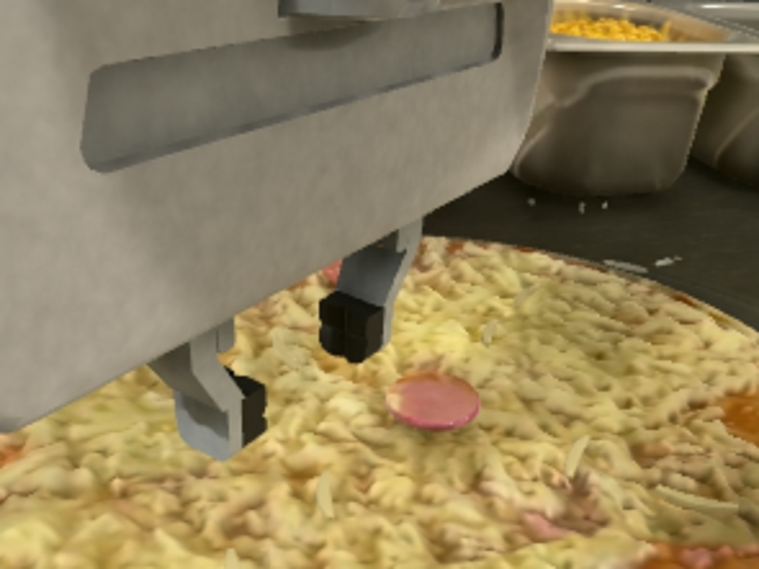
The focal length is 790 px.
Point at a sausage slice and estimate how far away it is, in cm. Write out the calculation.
Pixel: (446, 413)
Edges: (386, 401), (480, 401)
Size in the image = 480 - 386 = 94 px
Real size: about 3.4 cm
Depth = focal length * real size / size in the image = 790 * 3.4 / 94 = 28.6 cm
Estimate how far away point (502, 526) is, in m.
0.245
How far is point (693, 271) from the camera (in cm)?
44.8
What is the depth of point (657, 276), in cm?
43.8
